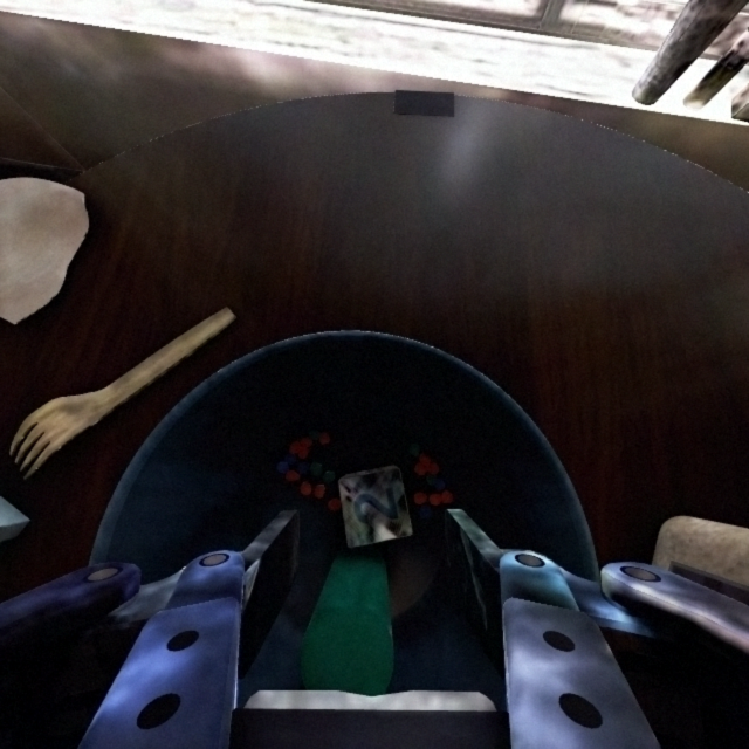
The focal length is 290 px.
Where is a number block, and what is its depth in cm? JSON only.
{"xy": [364, 500], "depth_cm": 13.6}
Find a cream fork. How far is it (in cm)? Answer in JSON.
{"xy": [66, 411], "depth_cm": 16.8}
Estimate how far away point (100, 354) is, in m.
0.19
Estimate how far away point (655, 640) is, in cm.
4.9
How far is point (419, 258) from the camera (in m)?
0.21
